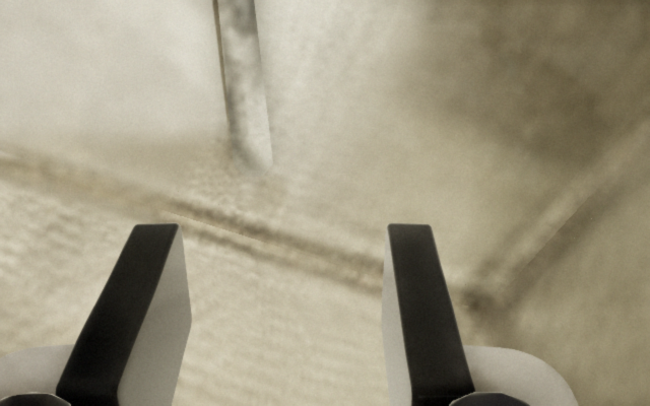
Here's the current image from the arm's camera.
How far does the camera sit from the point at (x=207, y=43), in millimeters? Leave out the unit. 194
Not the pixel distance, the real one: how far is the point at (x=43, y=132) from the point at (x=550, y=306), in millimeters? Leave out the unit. 187
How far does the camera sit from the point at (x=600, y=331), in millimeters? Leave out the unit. 207
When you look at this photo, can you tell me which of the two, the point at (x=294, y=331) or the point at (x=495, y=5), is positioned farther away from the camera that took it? point at (x=294, y=331)
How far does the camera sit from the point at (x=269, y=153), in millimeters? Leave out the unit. 214
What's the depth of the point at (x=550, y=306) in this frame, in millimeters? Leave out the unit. 234
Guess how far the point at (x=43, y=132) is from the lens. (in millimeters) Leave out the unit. 212
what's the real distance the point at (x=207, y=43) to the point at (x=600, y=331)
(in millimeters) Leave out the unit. 154
